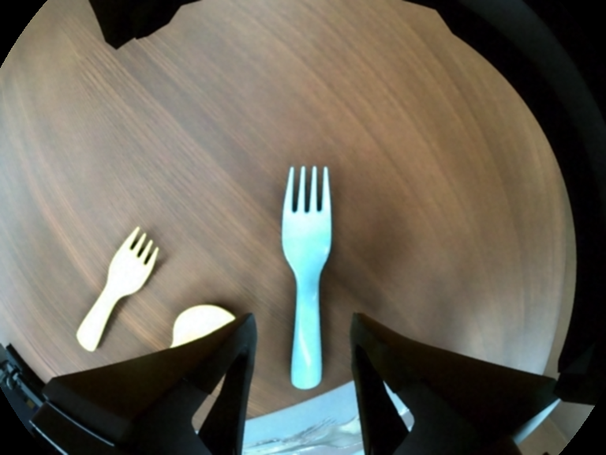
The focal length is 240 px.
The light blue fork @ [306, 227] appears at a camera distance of 119 millimeters.
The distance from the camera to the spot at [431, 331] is 157 millimeters.
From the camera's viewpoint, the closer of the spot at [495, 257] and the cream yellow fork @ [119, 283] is the cream yellow fork @ [119, 283].
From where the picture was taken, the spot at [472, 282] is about 149 millimeters away.
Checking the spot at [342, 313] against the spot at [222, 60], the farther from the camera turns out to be the spot at [342, 313].
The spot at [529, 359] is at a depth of 232 millimeters.
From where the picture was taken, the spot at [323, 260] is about 121 millimeters away.
